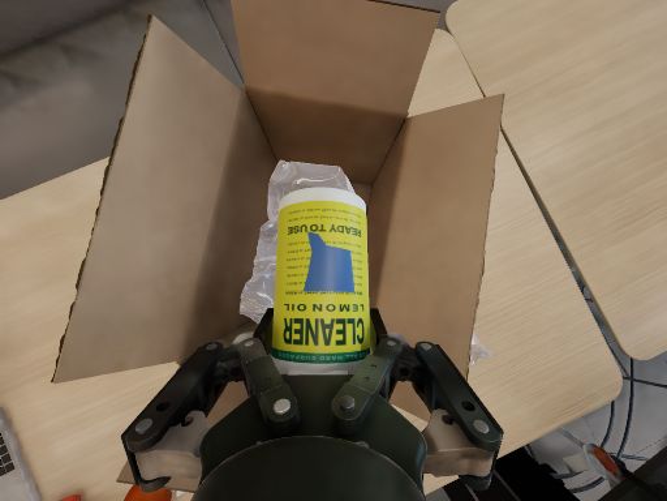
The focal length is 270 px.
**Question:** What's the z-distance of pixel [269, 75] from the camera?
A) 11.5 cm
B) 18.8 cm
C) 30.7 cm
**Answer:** C)

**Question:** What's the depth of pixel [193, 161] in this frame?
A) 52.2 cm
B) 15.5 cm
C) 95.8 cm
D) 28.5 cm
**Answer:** D)

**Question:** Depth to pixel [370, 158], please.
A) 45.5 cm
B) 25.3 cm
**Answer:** A)

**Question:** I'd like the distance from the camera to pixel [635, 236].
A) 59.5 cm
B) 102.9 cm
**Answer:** A)

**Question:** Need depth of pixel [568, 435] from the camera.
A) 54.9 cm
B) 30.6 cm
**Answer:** A)

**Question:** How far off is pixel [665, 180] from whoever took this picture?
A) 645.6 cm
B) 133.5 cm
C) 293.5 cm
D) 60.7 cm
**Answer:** D)

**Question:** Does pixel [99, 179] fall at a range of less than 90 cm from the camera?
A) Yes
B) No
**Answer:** A)

